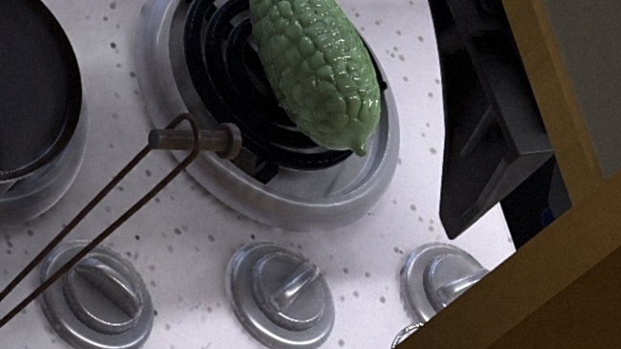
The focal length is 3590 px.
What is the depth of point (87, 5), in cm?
150.9
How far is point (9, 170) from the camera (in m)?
1.329
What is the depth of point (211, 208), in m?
1.497
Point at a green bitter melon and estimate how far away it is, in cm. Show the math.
Position in the image: (324, 86)
Opposite edges: (272, 90), (369, 55)
Span in pixels = √((369 − 272)² + (90 − 55)²) = 103 px
Real span ≈ 4.3 cm
Depth = focal length × real span / span in pixels = 3590 × 4.3 / 103 = 149.9 cm
